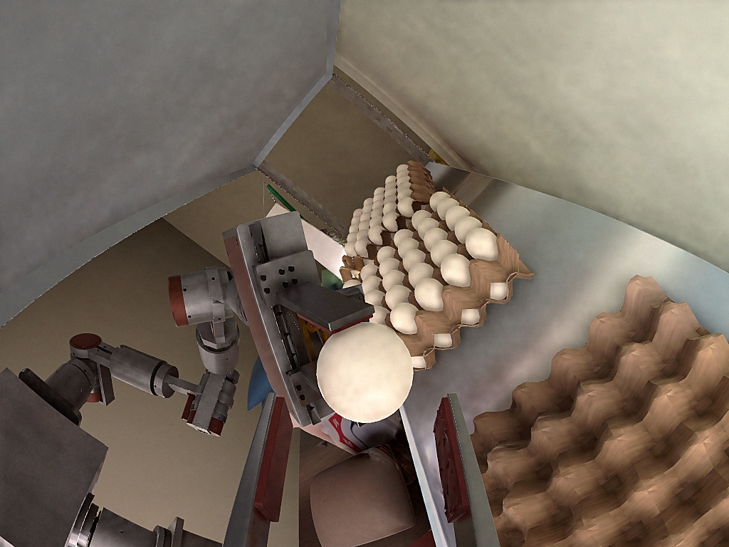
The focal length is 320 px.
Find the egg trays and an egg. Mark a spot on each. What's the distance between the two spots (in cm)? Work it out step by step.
Egg trays: pixel (441, 342), depth ≈ 41.8 cm
Egg: pixel (380, 369), depth ≈ 11.2 cm
Offset across the image ≈ 11.4 cm
Depth offset = 41.8 − 11.2 = 30.6 cm
Total distance = √(offset across the image² + depth offset²) = √(11.4² + 30.6²) = 32.7 cm
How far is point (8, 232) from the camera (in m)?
0.118
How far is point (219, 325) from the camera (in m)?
0.409
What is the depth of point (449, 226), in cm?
48.3
